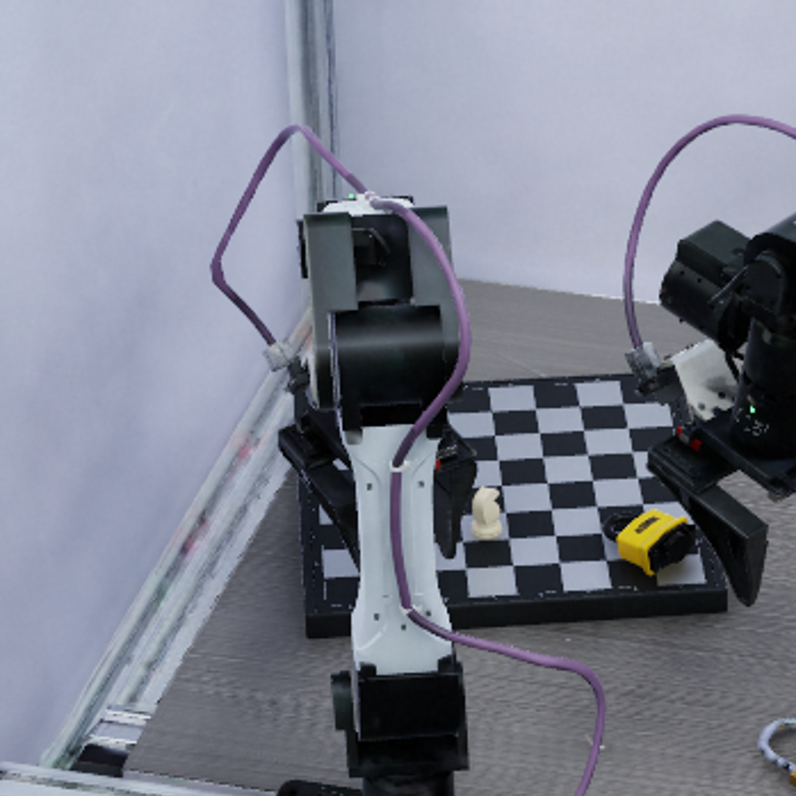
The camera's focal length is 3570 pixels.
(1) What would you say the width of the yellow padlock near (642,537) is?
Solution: 0.05 metres
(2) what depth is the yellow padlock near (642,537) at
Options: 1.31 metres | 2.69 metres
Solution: 2.69 metres
